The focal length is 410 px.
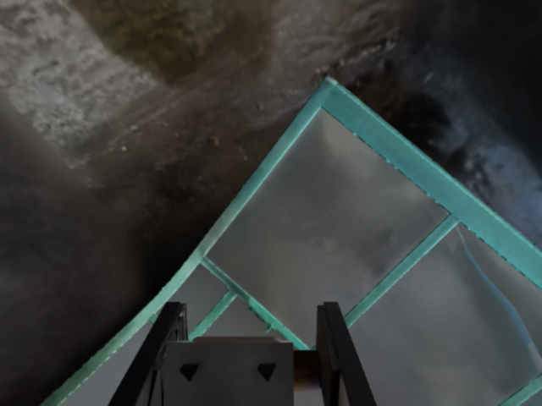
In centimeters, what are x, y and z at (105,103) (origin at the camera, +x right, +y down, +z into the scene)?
(-8.1, -4.9, 19.8)

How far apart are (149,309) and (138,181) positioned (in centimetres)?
7.2

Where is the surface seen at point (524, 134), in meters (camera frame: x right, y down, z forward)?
(0.143, -0.039, 0.229)

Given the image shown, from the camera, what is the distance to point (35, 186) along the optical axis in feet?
0.685

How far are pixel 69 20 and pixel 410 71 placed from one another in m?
0.191

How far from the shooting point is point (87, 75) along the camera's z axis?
18.7 cm

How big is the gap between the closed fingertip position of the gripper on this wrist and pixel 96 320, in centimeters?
10.5

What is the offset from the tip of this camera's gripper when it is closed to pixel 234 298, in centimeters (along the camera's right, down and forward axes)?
(-1.2, -0.6, 3.7)

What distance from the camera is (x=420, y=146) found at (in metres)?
0.261

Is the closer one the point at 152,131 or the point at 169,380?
the point at 169,380

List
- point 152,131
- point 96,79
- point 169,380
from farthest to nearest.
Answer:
1. point 152,131
2. point 96,79
3. point 169,380

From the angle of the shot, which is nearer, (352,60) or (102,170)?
(102,170)

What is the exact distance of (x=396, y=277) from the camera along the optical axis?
0.200 meters

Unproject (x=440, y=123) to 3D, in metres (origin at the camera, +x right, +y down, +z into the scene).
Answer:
(0.106, -0.050, 0.254)

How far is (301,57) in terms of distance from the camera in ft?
0.745

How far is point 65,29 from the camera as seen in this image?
0.173m

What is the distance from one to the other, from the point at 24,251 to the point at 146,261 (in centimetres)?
6.6

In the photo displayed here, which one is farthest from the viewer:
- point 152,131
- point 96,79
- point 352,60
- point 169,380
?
point 352,60

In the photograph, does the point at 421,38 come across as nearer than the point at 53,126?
No

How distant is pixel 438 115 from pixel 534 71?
5.4cm

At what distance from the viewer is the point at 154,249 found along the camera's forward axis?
0.249 metres

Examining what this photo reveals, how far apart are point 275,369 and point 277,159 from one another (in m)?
0.127

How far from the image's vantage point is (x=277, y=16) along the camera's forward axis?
8.18 inches

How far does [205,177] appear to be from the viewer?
0.250 metres

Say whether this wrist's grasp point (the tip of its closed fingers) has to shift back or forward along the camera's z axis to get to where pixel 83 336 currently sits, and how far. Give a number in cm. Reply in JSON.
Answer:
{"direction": "forward", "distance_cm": 4.5}

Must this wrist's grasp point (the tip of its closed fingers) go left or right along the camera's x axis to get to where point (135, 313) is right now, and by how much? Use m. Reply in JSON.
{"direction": "left", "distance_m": 0.071}
